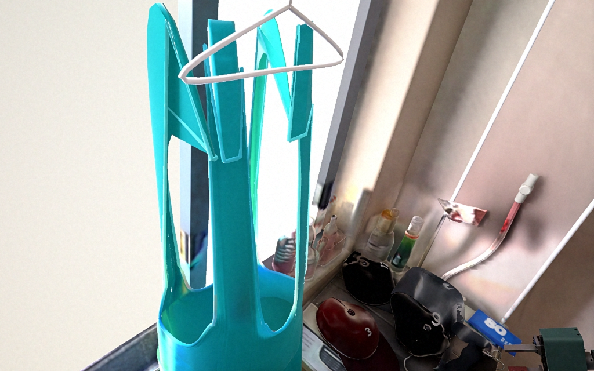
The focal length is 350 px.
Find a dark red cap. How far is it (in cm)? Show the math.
Location: (366, 349)
Endpoints: (335, 350), (377, 325)
Span in the image = sqrt((377 - 335)**2 + (350 - 325)**2) = 49 px
Physical span ~ 12.7 cm
Distance = focal length * physical span / span in the image = 350 * 12.7 / 49 = 90.7 cm
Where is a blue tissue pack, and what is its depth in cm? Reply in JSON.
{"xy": [498, 331], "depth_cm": 100.2}
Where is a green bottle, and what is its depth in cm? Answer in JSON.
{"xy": [397, 262], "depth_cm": 113.9}
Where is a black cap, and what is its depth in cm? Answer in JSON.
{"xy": [407, 302], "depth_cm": 96.4}
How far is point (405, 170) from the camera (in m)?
1.129
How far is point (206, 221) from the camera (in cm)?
69.5
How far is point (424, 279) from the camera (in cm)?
106.6
